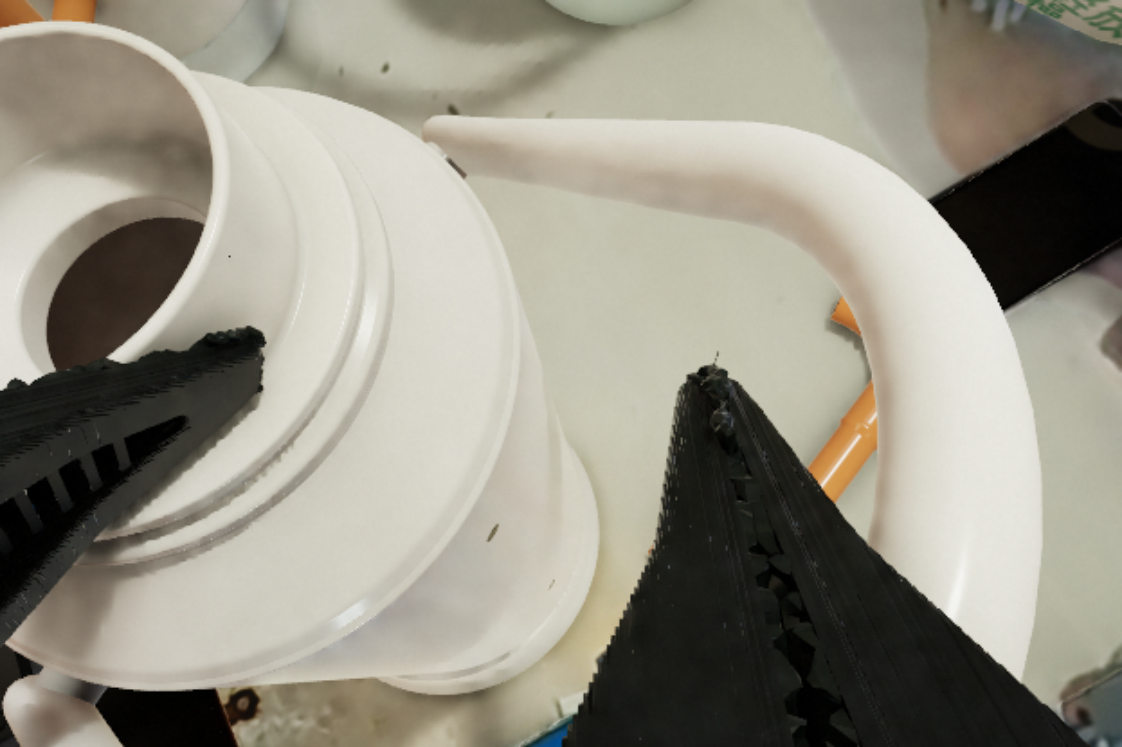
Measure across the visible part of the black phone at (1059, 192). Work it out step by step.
True size ~ 8.0 cm
Edges: (1028, 142), (1098, 253)
Size in the image = sqrt((1098 - 1028)**2 + (253 - 142)**2) = 131 px
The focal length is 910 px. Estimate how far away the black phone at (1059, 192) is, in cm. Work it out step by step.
Depth = focal length * true size / size in the image = 910 * 8.0 / 131 = 55.6 cm
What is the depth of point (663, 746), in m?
0.055
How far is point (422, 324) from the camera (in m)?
0.189
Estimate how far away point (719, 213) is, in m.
0.183
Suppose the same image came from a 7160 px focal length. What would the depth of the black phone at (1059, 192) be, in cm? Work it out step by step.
Depth = focal length * true size / size in the image = 7160 * 8.0 / 131 = 437.3 cm
